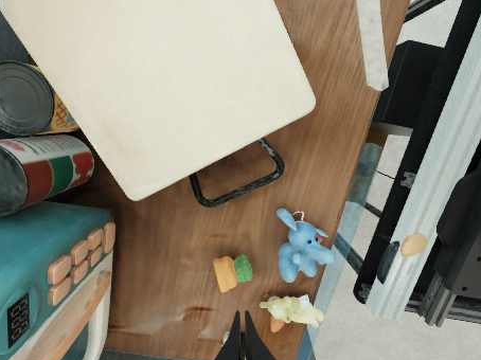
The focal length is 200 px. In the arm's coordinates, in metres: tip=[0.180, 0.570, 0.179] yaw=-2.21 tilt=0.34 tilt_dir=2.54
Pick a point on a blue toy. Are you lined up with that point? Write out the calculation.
Blue toy: pixel (308, 238)
Spot straight below the gripper: (238, 236)
Error right in the image ≈ 0.079 m
Error up in the image ≈ 0.015 m
Image right, in the arm's axes = (cos(yaw), sin(yaw)) = (cos(-2.21), sin(-2.21)) = (-0.597, -0.803)
Image up, in the arm's axes = (-sin(yaw), cos(yaw)) = (0.803, -0.597)
Move = error right × image right + error up × image up = 0.079 × (-0.597, -0.803) + 0.015 × (0.803, -0.597) = (-0.035, -0.072) m
Goal = tip + move = (0.180, 0.570) + (-0.035, -0.072) = (0.145, 0.498) m
Distance to move = √((-0.035)² + (-0.072)²) = 0.080 m
Lined up (within 0.02 m)? 0.080 ≥ 0.02, so no
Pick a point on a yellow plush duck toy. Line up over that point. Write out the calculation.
Yellow plush duck toy: pixel (280, 311)
Spot straight below the gripper: (238, 236)
Error right in the image ≈ 0.054 m
Error up in the image ≈ -0.094 m
Image right, in the arm's axes = (cos(yaw), sin(yaw)) = (cos(-2.21), sin(-2.21)) = (-0.597, -0.803)
Image up, in the arm's axes = (-sin(yaw), cos(yaw)) = (0.803, -0.597)
Move = error right × image right + error up × image up = 0.054 × (-0.597, -0.803) + (-0.094) × (0.803, -0.597) = (-0.108, 0.013) m
Goal = tip + move = (0.180, 0.570) + (-0.108, 0.013) = (0.072, 0.583) m
Distance to move = √((-0.108)² + 0.013²) = 0.109 m
Lined up already (within 0.02 m)? 0.109 ≥ 0.02, so no
